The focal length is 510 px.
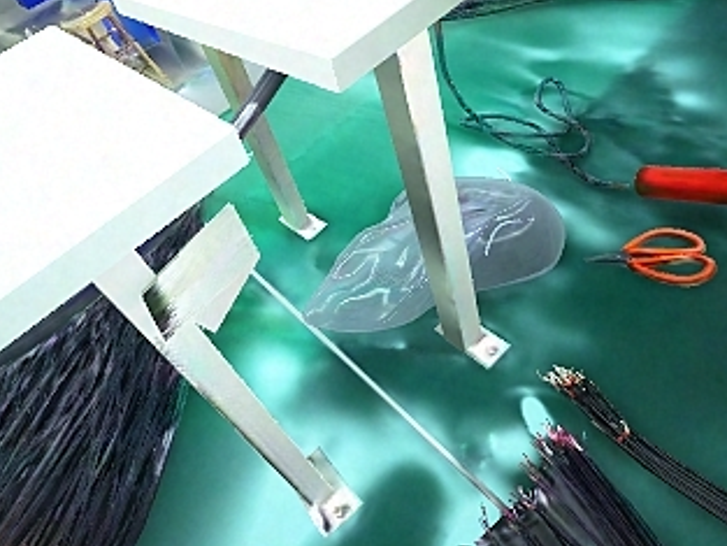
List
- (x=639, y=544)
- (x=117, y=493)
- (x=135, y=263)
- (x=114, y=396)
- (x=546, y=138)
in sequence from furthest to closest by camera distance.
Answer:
(x=546, y=138) > (x=114, y=396) > (x=117, y=493) > (x=639, y=544) > (x=135, y=263)

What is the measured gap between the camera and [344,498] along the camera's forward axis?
52.3 centimetres

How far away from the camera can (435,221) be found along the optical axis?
0.429 metres

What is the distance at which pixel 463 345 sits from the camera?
1.897 ft

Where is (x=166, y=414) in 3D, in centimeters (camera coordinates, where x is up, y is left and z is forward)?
(-15.7, 23.2, 58.3)

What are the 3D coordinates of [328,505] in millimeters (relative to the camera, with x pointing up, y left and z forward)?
(-208, 43, 521)

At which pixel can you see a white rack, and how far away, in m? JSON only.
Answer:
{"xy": [265, 433], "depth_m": 0.400}

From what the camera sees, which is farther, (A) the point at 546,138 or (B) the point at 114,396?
(A) the point at 546,138

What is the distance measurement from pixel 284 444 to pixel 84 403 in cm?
26.9

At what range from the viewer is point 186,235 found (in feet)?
2.456

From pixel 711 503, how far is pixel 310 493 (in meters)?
0.307

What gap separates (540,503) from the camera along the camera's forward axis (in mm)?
485

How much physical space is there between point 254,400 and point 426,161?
0.211 metres

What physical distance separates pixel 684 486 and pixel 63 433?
0.553 m

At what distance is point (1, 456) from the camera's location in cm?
49.0

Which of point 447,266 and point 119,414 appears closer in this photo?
point 447,266

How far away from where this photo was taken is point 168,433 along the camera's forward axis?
0.585 m

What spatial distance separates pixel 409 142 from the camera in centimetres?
36.8
